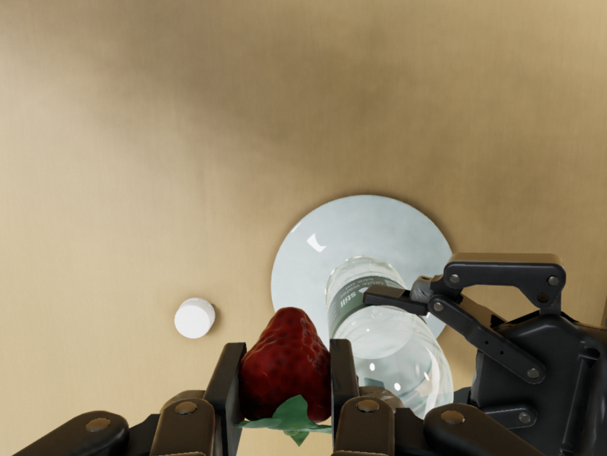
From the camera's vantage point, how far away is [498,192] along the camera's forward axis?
40.6 cm

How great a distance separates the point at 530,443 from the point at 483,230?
7.30 inches

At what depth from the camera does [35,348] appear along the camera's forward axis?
442 millimetres

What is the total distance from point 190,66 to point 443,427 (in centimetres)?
35.1

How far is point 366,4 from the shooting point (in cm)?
38.0

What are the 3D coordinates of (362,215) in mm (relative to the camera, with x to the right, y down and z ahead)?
(48, -10, 405)

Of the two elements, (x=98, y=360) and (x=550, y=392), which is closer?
(x=550, y=392)

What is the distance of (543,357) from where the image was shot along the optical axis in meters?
0.259

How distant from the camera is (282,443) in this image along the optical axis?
0.456 metres

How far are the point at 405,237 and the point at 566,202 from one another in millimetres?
135

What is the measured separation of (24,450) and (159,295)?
33.4cm

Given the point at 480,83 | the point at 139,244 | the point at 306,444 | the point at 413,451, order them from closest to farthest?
the point at 413,451, the point at 480,83, the point at 139,244, the point at 306,444

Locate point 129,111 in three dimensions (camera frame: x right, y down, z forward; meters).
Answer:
(-0.136, -0.091, 0.400)

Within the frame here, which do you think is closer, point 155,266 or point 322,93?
point 322,93

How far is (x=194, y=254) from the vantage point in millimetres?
422

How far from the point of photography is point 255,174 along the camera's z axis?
1.337 feet

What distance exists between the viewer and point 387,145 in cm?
40.0
